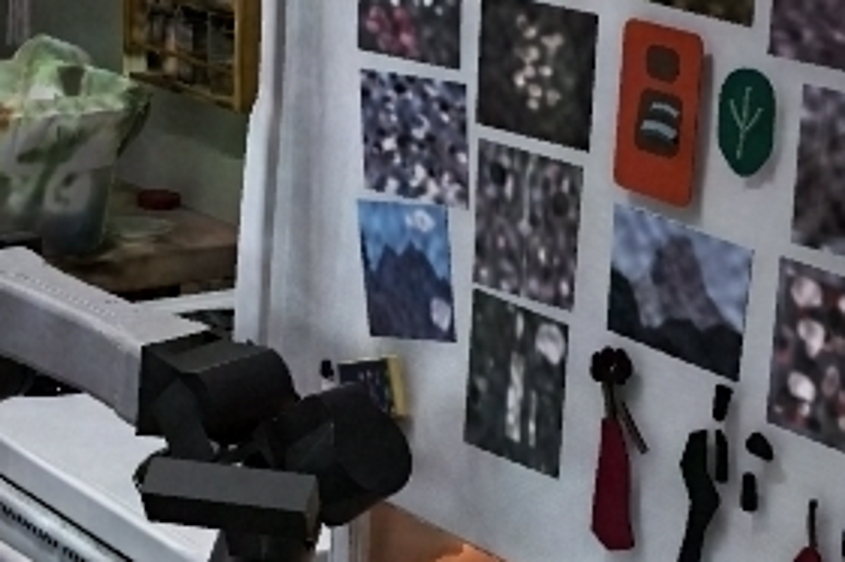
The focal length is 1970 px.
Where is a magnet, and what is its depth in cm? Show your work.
Location: (611, 455)
Edges: (619, 348), (619, 549)
Span in pixels = 549 - 348 = 201 px
Actual span: about 11.3 cm
Depth = focal length * actual span / span in pixels = 1970 * 11.3 / 201 = 110.8 cm
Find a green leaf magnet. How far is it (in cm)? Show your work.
Location: (744, 94)
Edges: (747, 69), (747, 177)
Span in pixels = 177 - 69 = 108 px
Actual span: about 5.2 cm
Depth = focal length * actual span / span in pixels = 1970 * 5.2 / 108 = 94.9 cm
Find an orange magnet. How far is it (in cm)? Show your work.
Location: (666, 121)
Edges: (651, 197), (664, 24)
Span in pixels = sqrt((664 - 651)^2 + (197 - 24)^2) = 173 px
Actual span: about 8.8 cm
Depth = focal length * actual span / span in pixels = 1970 * 8.8 / 173 = 100.2 cm
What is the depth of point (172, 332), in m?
1.175
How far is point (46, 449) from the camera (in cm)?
190.8
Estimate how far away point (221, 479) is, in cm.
104.7
